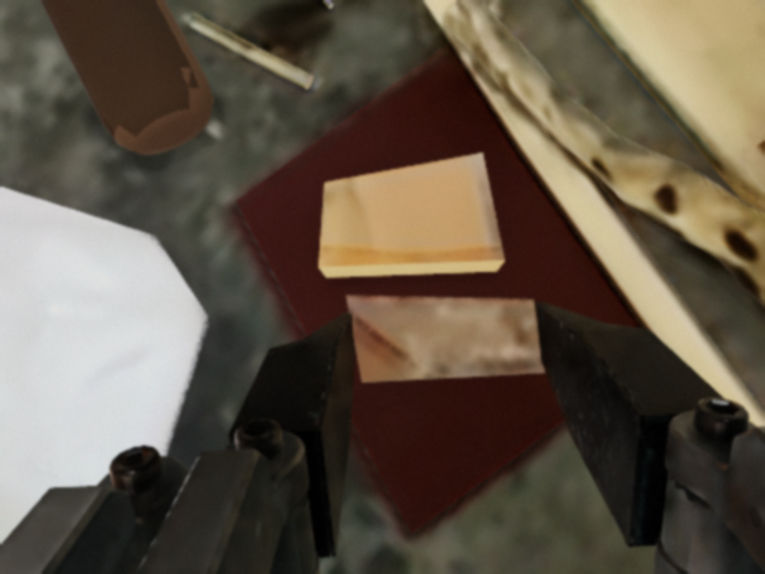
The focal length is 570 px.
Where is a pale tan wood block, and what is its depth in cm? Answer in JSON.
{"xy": [450, 202], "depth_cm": 16.2}
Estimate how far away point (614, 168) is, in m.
0.16
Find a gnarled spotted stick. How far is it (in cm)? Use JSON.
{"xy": [655, 183], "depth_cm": 16.0}
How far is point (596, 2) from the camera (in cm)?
18.4
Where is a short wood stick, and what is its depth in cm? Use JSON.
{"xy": [275, 66], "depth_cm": 18.8}
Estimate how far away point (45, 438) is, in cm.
17.4
